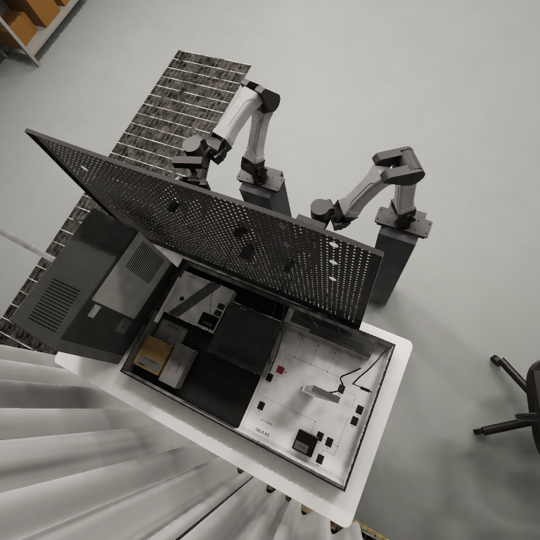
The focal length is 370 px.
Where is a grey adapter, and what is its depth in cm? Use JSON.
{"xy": [186, 358], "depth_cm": 128.9}
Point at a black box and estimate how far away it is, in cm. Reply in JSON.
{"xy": [306, 447], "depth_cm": 114.6}
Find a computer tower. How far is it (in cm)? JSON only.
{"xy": [73, 294], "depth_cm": 110.3}
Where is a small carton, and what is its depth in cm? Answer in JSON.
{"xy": [153, 356], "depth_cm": 131.6}
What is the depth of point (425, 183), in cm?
237.4
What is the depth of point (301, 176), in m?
2.535
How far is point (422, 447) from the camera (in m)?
1.865
